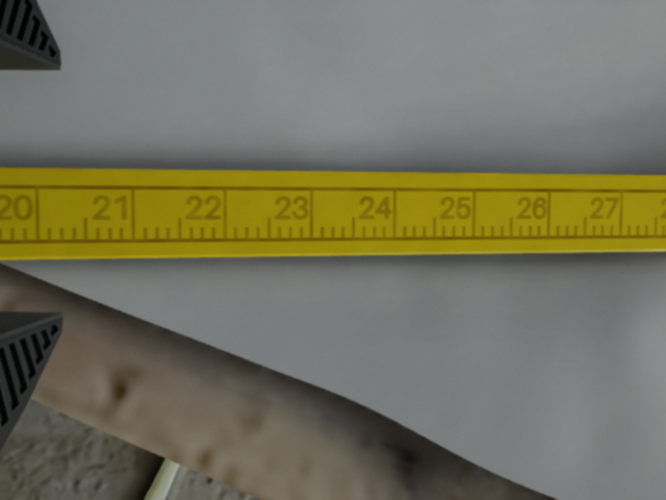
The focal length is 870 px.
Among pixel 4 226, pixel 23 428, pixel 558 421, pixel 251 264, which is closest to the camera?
pixel 4 226

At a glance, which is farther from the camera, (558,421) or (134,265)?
(558,421)

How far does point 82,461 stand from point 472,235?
782mm

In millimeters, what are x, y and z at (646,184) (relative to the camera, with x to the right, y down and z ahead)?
(103, -21, 282)

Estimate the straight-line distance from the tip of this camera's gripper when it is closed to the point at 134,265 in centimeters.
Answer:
5.6

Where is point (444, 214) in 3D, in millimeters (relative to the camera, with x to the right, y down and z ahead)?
(35, -11, 266)

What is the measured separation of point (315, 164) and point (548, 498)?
5.67 inches

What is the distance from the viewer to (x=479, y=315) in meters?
0.275

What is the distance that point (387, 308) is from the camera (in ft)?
0.882

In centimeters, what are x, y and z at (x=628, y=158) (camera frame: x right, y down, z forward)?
(10.5, -3.2, 30.5)

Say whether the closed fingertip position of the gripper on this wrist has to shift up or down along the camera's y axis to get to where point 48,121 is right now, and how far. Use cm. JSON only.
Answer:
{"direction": "up", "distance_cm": 2.3}

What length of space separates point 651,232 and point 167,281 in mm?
157

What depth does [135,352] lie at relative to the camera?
0.862 feet

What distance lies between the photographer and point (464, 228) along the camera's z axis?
0.268m

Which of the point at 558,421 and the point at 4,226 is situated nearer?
the point at 4,226

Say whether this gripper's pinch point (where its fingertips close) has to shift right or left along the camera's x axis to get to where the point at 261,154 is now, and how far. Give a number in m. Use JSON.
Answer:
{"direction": "right", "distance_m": 0.053}

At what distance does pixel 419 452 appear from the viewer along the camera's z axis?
11.37 inches

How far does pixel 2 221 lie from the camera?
0.779 feet

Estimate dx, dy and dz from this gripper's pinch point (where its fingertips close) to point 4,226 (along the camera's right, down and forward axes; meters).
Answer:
(-0.015, 0.007, 0.035)

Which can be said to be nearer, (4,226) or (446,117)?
(4,226)

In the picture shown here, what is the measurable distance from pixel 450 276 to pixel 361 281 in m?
0.029

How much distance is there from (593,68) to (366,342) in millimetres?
126

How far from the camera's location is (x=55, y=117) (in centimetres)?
24.6

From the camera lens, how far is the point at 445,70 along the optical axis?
0.922ft

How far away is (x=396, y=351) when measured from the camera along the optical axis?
268mm

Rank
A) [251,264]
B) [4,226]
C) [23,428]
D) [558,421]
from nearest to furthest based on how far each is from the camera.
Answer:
1. [4,226]
2. [251,264]
3. [558,421]
4. [23,428]

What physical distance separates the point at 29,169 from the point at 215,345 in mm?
72
